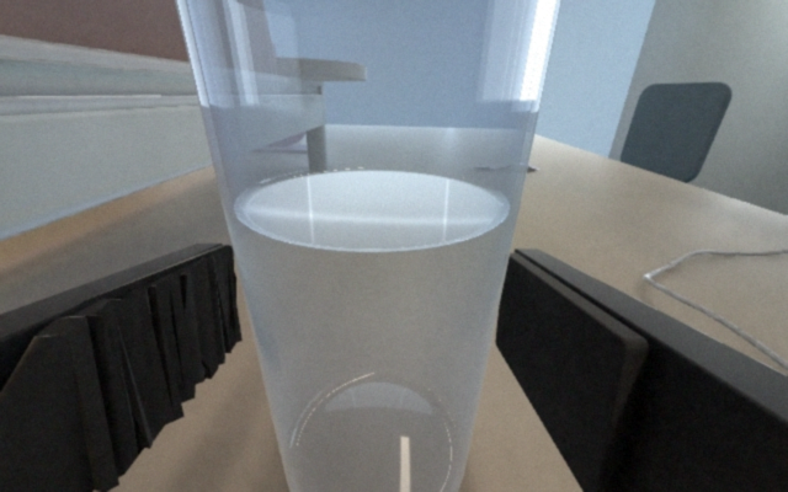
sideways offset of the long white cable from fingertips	7.5 inches to the right
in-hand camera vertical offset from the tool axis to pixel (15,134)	1.8 inches up
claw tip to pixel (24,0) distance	6.6 inches
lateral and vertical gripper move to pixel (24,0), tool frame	5.0 inches to the left / 3.7 inches up
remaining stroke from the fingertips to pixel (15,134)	1.2 inches
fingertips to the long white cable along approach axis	2.6 inches
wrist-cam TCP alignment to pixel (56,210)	4.7 inches to the left / 0.7 inches up
